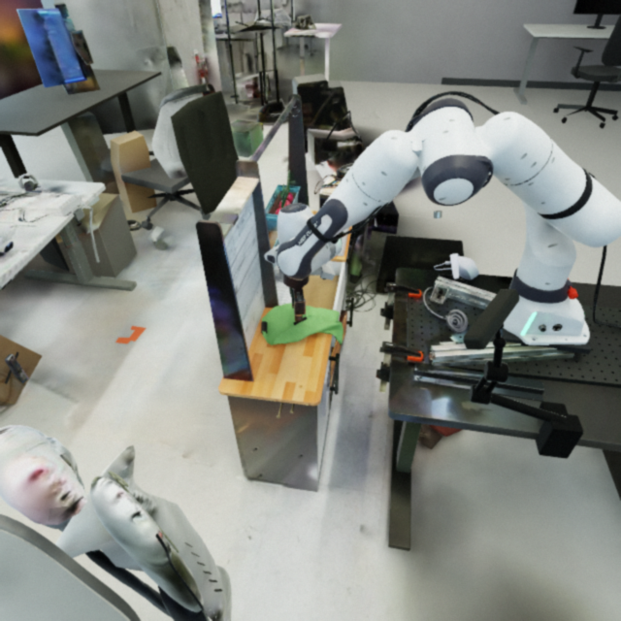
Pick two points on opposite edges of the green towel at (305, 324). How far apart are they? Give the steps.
Physical span ≈ 26.4 cm
Edge pixels: (261, 324), (342, 324)
Apparent span = 342 - 261 = 81 px
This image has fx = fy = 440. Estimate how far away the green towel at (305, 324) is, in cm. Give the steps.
Depth = focal length × physical span / apparent span = 440 × 26.4 / 81 = 143.4 cm
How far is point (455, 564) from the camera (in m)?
1.43
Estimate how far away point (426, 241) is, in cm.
275.9
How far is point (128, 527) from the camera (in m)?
0.59
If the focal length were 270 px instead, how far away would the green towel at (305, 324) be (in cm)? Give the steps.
Depth = focal length × physical span / apparent span = 270 × 26.4 / 81 = 88.0 cm
